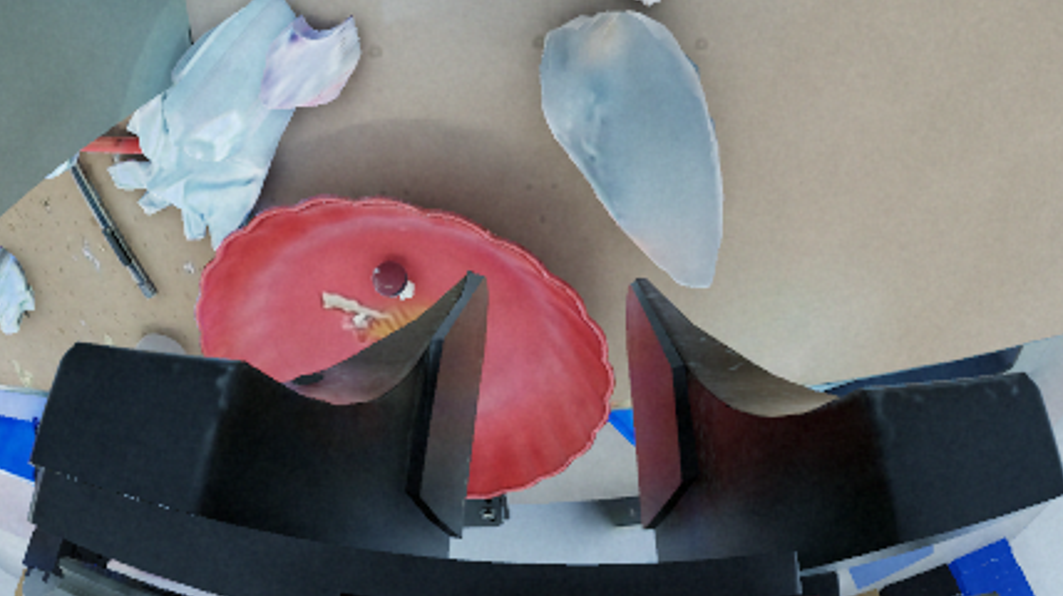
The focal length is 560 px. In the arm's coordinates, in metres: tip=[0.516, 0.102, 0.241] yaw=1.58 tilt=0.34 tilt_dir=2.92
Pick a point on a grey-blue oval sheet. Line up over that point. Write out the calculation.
Grey-blue oval sheet: pixel (674, 204)
Spot straight below the gripper: (534, 86)
Error right in the picture ~ 0.056 m
Error up in the picture ~ -0.028 m
Picture right, in the arm's axes = (cos(yaw), sin(yaw)) = (cos(1.58), sin(1.58)) = (-0.009, 1.000)
Picture up, in the arm's axes = (-sin(yaw), cos(yaw)) = (-1.000, -0.009)
Move = error right * picture right + error up * picture up = 0.056 * (-0.009, 1.000) + (-0.028) * (-1.000, -0.009) = (0.027, 0.056) m
Target = tip + move = (0.516, 0.102) + (0.027, 0.056) = (0.543, 0.158) m
Distance to move = sqrt(0.027**2 + 0.056**2) = 0.062 m
Lined up before the move (within 0.02 m)? 0.062 >= 0.02, so no
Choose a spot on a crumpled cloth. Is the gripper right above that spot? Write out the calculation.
Crumpled cloth: pixel (199, 120)
Spot straight below the gripper: (534, 86)
Error right in the picture ~ -0.152 m
Error up in the picture ~ 0.010 m, after correcting for the viewing angle (in raw pixels, the point is below the landing spot)
Picture right, in the arm's axes = (cos(yaw), sin(yaw)) = (cos(1.58), sin(1.58)) = (-0.009, 1.000)
Picture up, in the arm's axes = (-sin(yaw), cos(yaw)) = (-1.000, -0.009)
Move = error right * picture right + error up * picture up = -0.152 * (-0.009, 1.000) + 0.010 * (-1.000, -0.009) = (-0.009, -0.152) m
Target = tip + move = (0.516, 0.102) + (-0.009, -0.152) = (0.507, -0.050) m
Distance to move = sqrt((-0.009)**2 + (-0.152)**2) = 0.152 m
Lined up (within 0.02 m)? 0.152 >= 0.02, so no
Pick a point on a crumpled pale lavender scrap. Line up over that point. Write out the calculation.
Crumpled pale lavender scrap: pixel (326, 68)
Spot straight below the gripper: (534, 86)
Error right in the picture ~ -0.099 m
Error up in the picture ~ 0.019 m
Picture right, in the arm's axes = (cos(yaw), sin(yaw)) = (cos(1.58), sin(1.58)) = (-0.009, 1.000)
Picture up, in the arm's axes = (-sin(yaw), cos(yaw)) = (-1.000, -0.009)
Move = error right * picture right + error up * picture up = -0.099 * (-0.009, 1.000) + 0.019 * (-1.000, -0.009) = (-0.018, -0.099) m
Target = tip + move = (0.516, 0.102) + (-0.018, -0.099) = (0.498, 0.003) m
Distance to move = sqrt((-0.018)**2 + (-0.099)**2) = 0.101 m
Lined up before the move (within 0.02 m)? 0.101 >= 0.02, so no
